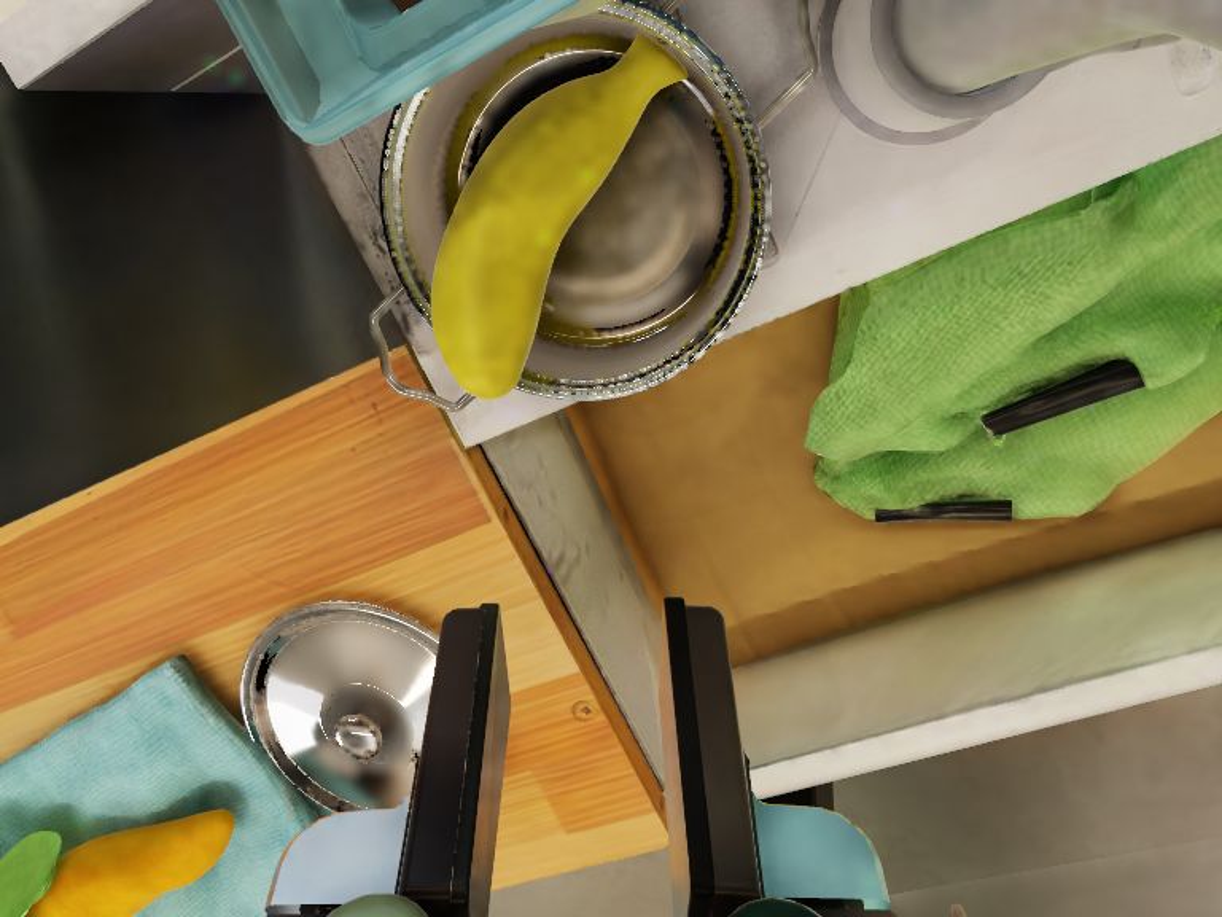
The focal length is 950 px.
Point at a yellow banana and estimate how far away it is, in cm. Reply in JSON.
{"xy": [514, 180], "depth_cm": 23.2}
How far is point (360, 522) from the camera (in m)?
0.314
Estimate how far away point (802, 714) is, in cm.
35.0
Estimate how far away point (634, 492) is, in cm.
38.9
